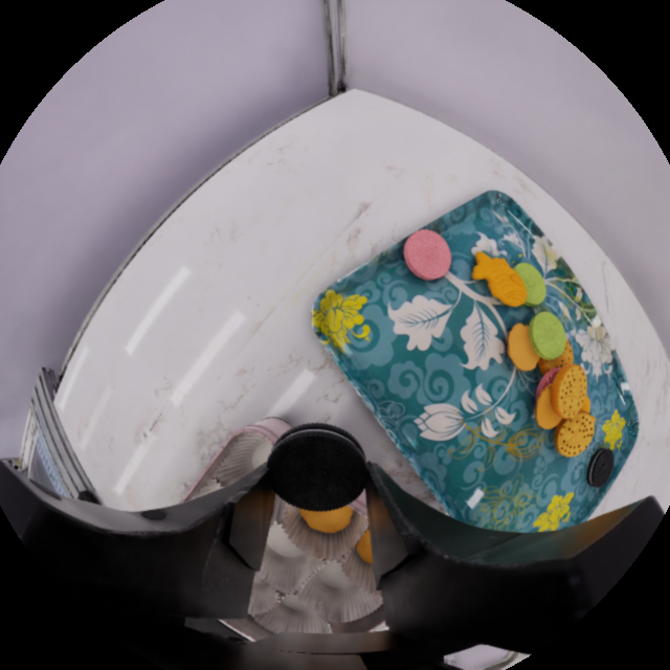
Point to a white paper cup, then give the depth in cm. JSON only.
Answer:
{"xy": [317, 587], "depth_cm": 15.5}

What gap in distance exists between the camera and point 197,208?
0.253 m

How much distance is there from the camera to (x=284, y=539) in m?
0.174

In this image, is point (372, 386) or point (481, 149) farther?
point (481, 149)

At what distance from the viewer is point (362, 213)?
0.778 ft

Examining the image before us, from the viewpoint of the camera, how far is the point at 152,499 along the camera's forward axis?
0.185 metres

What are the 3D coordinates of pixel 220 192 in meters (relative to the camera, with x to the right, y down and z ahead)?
(-0.137, -0.171, 0.256)

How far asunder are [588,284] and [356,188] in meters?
0.313

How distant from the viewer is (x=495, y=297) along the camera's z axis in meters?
0.207

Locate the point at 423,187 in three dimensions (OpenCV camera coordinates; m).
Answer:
(0.097, -0.162, 0.242)

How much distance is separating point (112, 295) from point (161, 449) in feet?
0.652

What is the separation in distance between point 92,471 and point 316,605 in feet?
0.995

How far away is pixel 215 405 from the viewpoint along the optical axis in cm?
20.5

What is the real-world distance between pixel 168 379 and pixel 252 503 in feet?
0.623

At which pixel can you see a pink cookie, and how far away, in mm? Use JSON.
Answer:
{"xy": [428, 251], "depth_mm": 204}

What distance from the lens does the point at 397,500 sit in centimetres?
6.7

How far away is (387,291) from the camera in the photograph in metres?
0.213

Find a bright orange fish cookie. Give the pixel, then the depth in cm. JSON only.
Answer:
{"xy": [509, 293], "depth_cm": 19.1}

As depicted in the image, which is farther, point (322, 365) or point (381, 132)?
point (381, 132)

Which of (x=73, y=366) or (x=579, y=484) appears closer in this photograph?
(x=579, y=484)
